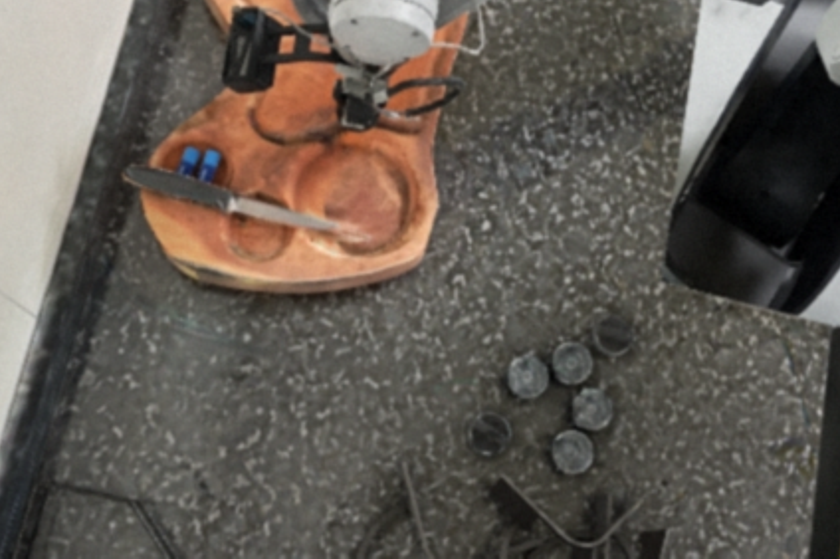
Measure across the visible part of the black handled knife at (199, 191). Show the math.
Real span ≈ 19.5 cm
Edge pixels: (123, 168), (321, 229)
Apparent span = √((321 − 123)² + (229 − 168)²) = 207 px
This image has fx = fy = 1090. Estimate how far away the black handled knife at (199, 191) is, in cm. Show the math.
Distance from the camera = focal length × real span / apparent span = 1090 × 19.5 / 207 = 102.7 cm
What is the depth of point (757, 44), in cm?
188.0
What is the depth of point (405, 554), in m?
1.048
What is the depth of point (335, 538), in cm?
103.9
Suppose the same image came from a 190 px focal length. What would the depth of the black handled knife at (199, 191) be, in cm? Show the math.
Distance from the camera = focal length × real span / apparent span = 190 × 19.5 / 207 = 17.9 cm
